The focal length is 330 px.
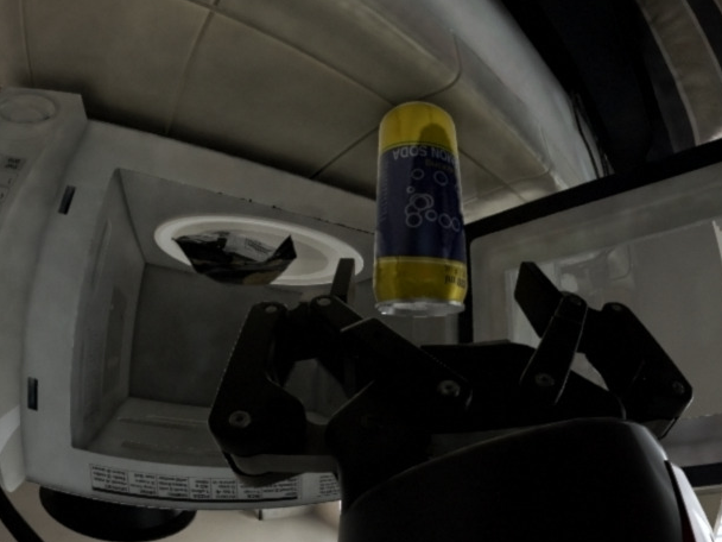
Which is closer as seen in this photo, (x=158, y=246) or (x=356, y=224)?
(x=356, y=224)

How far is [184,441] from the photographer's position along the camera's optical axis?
11.21 inches

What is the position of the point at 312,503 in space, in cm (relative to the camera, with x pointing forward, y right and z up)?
(23.4, -4.4, -20.0)

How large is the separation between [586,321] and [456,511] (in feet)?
0.350

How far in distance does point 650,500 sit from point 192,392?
0.598m

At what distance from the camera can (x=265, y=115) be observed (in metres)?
0.238

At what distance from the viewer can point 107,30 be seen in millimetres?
133

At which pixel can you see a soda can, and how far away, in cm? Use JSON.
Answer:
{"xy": [428, 214], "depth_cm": 18.4}

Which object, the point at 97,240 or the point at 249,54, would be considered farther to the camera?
the point at 97,240

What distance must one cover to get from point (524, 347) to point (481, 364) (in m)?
0.017

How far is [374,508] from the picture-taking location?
43 millimetres

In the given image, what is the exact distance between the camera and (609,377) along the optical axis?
99 mm

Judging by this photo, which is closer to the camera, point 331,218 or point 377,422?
point 377,422

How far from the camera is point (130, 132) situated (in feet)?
0.704

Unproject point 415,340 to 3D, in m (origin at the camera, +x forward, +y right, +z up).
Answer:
(0.393, 0.065, -0.085)

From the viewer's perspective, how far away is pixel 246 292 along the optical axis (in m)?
0.582

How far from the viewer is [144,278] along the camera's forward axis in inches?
19.11

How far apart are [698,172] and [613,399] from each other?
0.844 ft

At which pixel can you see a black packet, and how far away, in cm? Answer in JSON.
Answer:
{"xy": [232, 256], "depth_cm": 28.3}
